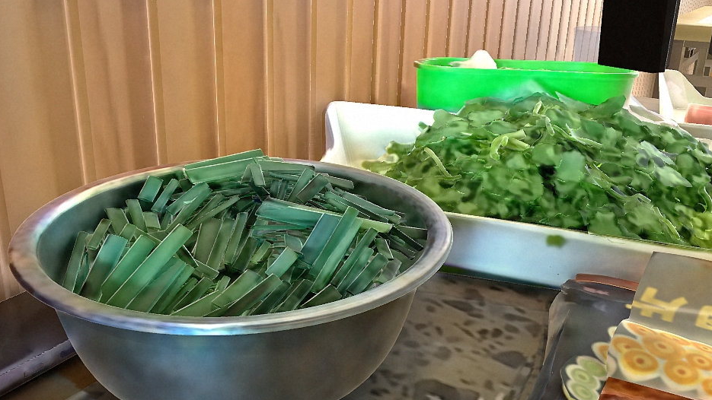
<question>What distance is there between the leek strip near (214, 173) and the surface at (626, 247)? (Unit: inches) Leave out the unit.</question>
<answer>9.6</answer>
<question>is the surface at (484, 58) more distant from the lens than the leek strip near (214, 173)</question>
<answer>yes</answer>
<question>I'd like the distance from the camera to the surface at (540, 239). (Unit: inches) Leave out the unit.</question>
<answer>16.3</answer>
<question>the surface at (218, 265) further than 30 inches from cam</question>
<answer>no</answer>
